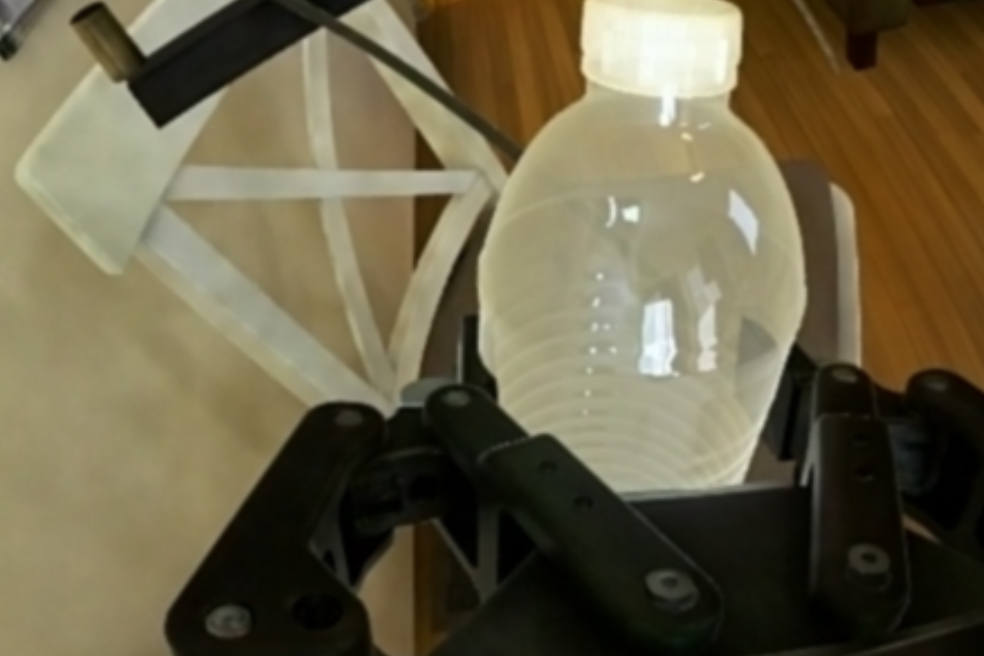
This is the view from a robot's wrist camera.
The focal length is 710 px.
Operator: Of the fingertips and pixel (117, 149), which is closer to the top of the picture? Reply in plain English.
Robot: Pixel (117, 149) is closer to the top edge than the fingertips.
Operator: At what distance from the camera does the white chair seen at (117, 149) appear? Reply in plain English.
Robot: Estimated at 42.4 centimetres.
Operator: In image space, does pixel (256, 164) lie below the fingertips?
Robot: No.
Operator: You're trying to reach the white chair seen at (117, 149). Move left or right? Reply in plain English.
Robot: Left for the white chair seen at (117, 149).
